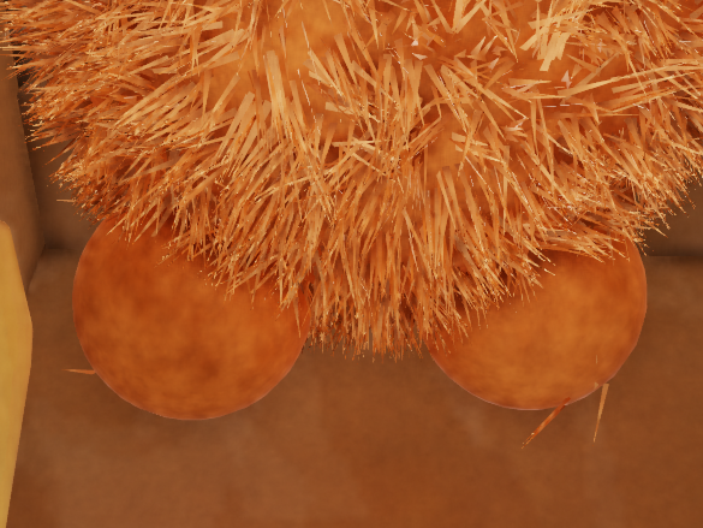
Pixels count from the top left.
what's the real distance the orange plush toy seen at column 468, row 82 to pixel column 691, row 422 approx. 8.8 centimeters
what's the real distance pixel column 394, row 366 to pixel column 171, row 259 approx. 6.4 centimeters
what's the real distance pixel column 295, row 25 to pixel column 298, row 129 approx. 1.0 centimeters
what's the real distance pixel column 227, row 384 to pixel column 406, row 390 approx. 5.3 centimeters
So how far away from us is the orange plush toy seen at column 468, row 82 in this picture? approx. 12.0 centimeters
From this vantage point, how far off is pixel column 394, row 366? approx. 19.7 centimeters
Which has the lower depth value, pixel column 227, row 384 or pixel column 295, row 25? pixel column 295, row 25
